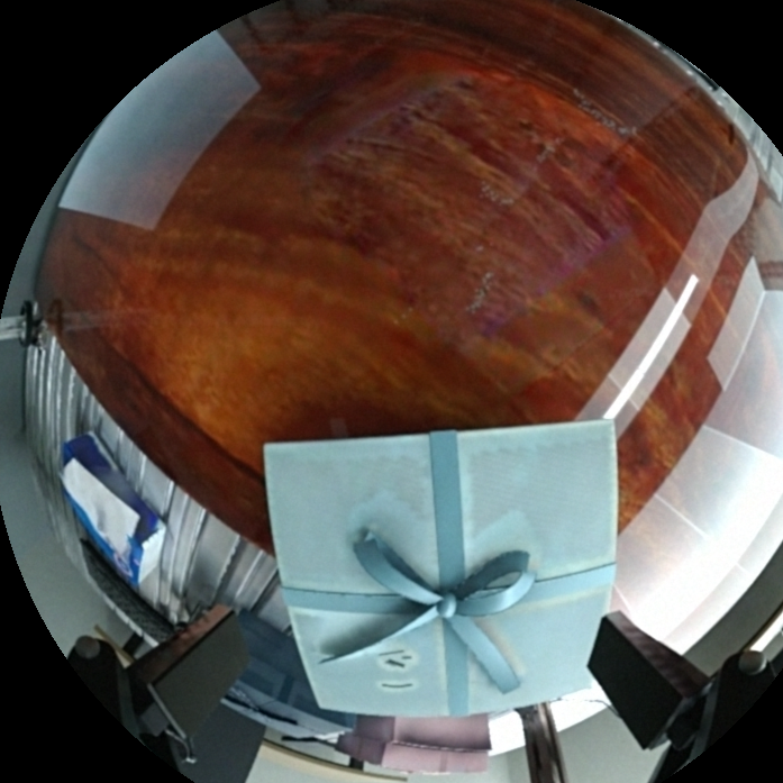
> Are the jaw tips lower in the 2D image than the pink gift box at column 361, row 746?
No.
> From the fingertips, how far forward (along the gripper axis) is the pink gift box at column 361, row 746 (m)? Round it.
Looking down the gripper's axis, the fingertips are behind the pink gift box at column 361, row 746 by 0.13 m.
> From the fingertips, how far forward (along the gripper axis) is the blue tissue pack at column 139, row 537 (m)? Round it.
Looking down the gripper's axis, the fingertips are behind the blue tissue pack at column 139, row 537 by 0.09 m.
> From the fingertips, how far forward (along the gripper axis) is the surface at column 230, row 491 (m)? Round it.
Looking down the gripper's axis, the fingertips are behind the surface at column 230, row 491 by 0.11 m.
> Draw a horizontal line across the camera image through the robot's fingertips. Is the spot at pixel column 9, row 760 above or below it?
The spot at pixel column 9, row 760 appears below the robot's fingertips in the camera image.
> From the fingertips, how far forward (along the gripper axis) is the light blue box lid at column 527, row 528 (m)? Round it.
Looking down the gripper's axis, the fingertips are behind the light blue box lid at column 527, row 528 by 0.03 m.
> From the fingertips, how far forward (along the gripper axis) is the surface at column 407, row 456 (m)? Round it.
Looking down the gripper's axis, the fingertips are behind the surface at column 407, row 456 by 0.03 m.
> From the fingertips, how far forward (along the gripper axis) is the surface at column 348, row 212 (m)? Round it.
Looking down the gripper's axis, the fingertips are behind the surface at column 348, row 212 by 0.06 m.
